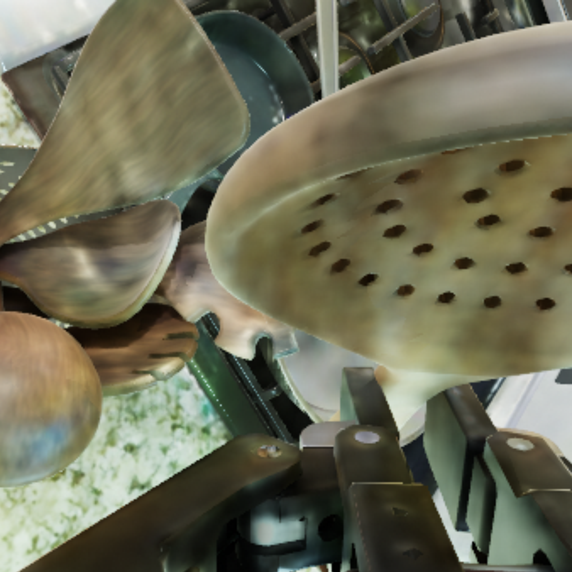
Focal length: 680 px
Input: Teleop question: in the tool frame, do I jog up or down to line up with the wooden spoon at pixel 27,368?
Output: down
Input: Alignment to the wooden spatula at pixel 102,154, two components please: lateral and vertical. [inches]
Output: 4.2 inches to the left and 2.0 inches up
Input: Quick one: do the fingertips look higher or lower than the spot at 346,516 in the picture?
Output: higher
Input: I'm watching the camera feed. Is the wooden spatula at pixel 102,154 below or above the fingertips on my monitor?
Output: above
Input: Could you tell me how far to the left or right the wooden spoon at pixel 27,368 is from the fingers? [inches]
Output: 4.8 inches to the left
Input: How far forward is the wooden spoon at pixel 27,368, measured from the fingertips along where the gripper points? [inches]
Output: 2.9 inches
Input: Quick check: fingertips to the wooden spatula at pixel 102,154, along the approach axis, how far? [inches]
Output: 5.6 inches
